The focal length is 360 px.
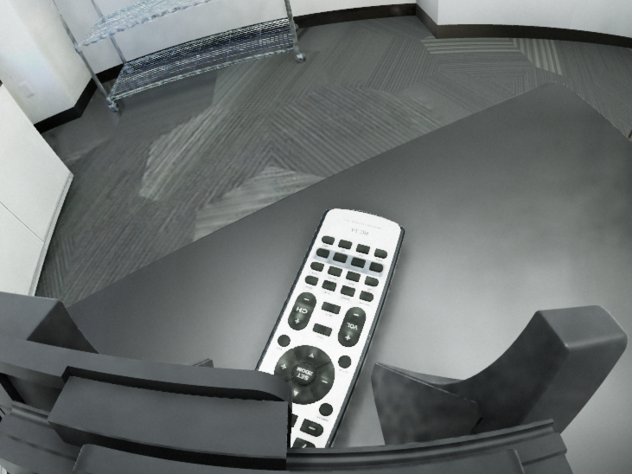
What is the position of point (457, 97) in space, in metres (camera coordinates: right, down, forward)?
(0.692, -0.667, 1.561)

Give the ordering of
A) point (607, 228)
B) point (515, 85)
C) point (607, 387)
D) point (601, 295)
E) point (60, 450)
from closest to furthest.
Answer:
point (60, 450)
point (607, 387)
point (601, 295)
point (607, 228)
point (515, 85)

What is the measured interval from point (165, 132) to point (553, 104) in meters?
1.776

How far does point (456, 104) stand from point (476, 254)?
157.1cm

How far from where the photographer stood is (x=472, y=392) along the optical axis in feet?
0.241

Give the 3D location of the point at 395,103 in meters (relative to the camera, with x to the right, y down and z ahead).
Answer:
(0.377, -0.618, 1.575)

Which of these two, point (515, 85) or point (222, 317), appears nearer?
point (222, 317)

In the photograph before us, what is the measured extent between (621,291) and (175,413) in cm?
26.3

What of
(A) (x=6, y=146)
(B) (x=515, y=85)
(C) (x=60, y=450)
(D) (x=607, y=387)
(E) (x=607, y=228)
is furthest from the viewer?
(B) (x=515, y=85)

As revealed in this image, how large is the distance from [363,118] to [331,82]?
1.137 feet

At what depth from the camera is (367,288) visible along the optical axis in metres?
0.186

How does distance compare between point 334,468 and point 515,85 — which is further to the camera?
point 515,85

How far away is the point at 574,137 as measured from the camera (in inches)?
9.82

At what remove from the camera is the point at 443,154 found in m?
0.255

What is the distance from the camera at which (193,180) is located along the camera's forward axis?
1.461m

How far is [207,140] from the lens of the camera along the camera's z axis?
1595 mm

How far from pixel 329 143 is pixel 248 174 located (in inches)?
14.28

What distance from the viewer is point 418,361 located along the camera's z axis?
0.598ft

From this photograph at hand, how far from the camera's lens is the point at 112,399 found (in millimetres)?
35

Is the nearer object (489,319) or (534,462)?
(534,462)

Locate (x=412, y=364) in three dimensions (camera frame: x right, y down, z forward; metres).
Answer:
(0.053, 0.068, 0.182)

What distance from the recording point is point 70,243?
136.9 centimetres

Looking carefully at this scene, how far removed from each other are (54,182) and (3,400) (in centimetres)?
192.5
